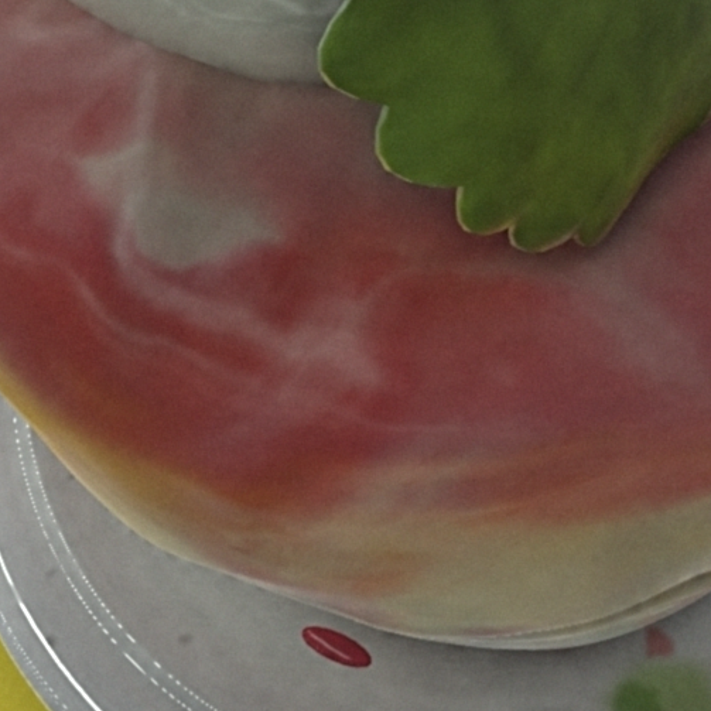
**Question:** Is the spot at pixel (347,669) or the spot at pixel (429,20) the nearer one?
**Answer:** The spot at pixel (429,20)

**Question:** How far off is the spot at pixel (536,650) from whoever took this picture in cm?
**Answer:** 8.4 cm

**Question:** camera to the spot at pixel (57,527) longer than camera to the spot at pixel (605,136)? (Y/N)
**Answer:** Y

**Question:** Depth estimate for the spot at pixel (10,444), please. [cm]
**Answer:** 9.7 cm

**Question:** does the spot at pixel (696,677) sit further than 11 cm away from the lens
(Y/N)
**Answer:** N

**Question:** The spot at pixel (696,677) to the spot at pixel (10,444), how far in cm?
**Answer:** 7.6 cm

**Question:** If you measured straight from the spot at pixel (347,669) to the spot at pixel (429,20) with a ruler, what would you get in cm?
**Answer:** 7.4 cm

